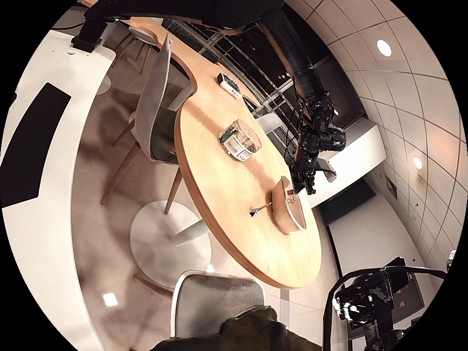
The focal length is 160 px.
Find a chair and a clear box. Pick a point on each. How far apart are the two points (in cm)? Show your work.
Chair: at (219, 301), depth ≈ 42.9 cm
Clear box: at (232, 137), depth ≈ 37.6 cm
Gap in the image plane ≈ 51.6 cm
Depth gap = 42.9 − 37.6 = 5.3 cm
Total distance = √(gap in the image plane² + depth gap²) = √(51.6² + 5.3²) = 51.9 cm
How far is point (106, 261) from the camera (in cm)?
54.8
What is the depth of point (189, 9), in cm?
15.9
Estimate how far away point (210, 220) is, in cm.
25.0
